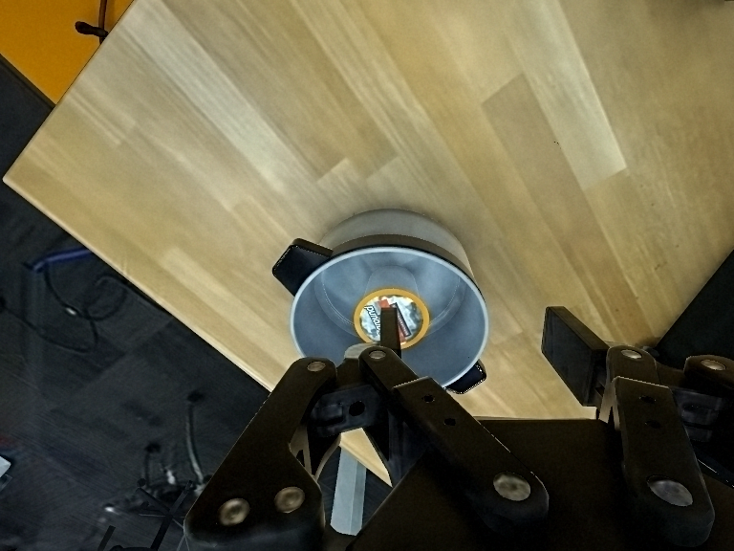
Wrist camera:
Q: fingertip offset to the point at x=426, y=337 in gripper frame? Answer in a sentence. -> Move 0.003 m to the left, 0.070 m down and 0.119 m forward.
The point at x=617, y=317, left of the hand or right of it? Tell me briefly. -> From what I can see, right.
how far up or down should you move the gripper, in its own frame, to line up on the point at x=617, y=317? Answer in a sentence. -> In the gripper frame, the vertical correction needed to align with the point at x=617, y=317 is 0.051 m down.
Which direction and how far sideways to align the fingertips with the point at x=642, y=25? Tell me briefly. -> 0.092 m to the right.
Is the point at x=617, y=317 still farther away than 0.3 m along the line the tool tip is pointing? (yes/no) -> no
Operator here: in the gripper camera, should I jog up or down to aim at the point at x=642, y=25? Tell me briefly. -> Up, in the camera frame.
